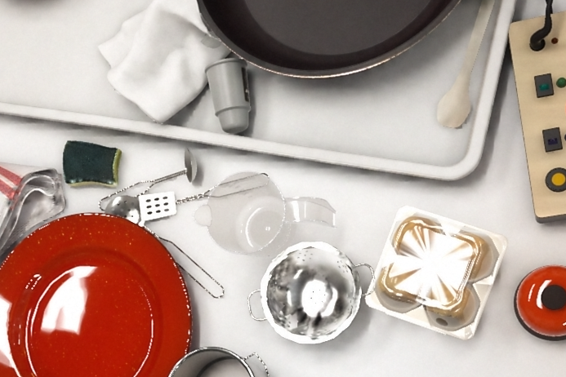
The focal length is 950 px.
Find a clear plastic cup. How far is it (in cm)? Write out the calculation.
Location: (249, 215)
Edges: (250, 256), (278, 186)
Apparent size = √((278 - 250)² + (256 - 186)²) = 75 px
Real size ≈ 7.3 cm
Depth = focal length · real size / apparent size = 950 · 7.3 / 75 = 92.5 cm
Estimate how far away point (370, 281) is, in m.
0.953
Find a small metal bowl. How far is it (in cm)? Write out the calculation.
Location: (315, 273)
Edges: (282, 335), (339, 250)
Apparent size = √((339 - 282)² + (335 - 250)²) = 102 px
Real size ≈ 10.1 cm
Depth = focal length · real size / apparent size = 950 · 10.1 / 102 = 94.1 cm
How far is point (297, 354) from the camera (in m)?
0.969
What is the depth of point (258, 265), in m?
0.996
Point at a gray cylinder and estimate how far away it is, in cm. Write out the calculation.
Location: (232, 106)
Edges: (225, 58), (230, 132)
Apparent size = √((230 - 225)² + (132 - 58)²) = 74 px
Real size ≈ 7.7 cm
Depth = focal length · real size / apparent size = 950 · 7.7 / 74 = 98.9 cm
